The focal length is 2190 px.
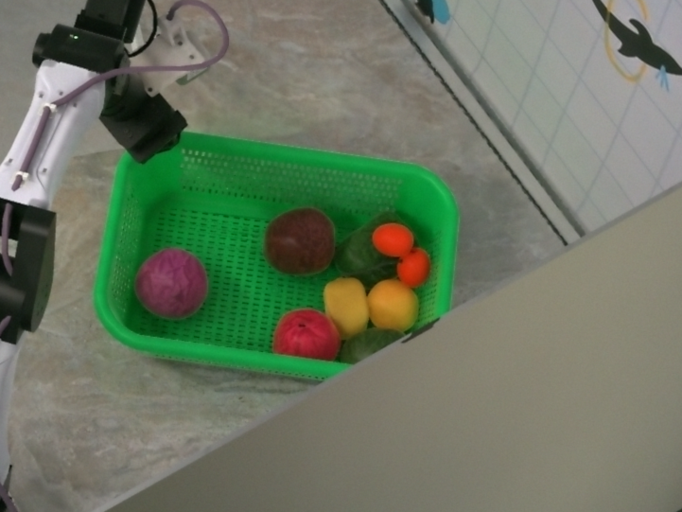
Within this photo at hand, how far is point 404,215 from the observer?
244.9 cm

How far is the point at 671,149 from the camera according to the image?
226.0cm

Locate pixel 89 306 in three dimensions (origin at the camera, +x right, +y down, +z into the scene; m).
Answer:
(-0.276, 0.055, 2.396)

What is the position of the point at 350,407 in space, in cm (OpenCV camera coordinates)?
(0.6, 9.9, 142.6)

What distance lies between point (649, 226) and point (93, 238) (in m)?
1.068

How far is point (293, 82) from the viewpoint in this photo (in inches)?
100.40

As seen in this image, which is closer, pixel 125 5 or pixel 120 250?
pixel 125 5

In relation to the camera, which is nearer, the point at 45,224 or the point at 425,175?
the point at 45,224

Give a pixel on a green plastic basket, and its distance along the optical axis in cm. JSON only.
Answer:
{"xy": [164, 174], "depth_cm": 242.8}

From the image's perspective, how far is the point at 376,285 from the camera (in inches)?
93.96

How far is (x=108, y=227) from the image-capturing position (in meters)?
2.327

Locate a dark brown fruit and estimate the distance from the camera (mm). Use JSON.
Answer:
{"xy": [303, 237], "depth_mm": 2368}

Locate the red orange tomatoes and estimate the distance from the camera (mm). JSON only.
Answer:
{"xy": [410, 258], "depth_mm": 2371}

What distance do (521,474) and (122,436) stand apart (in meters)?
0.609

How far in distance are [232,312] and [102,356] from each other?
0.151 metres

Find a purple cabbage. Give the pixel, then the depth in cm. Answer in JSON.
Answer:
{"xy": [182, 275], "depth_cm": 233.6}

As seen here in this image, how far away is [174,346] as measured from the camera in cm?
227.1

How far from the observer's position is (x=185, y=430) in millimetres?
2339

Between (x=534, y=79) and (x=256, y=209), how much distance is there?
13.59 inches

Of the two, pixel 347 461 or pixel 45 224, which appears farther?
pixel 45 224

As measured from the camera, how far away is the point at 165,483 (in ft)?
4.379

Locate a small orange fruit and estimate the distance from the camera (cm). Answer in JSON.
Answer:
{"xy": [386, 300], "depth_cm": 236.9}
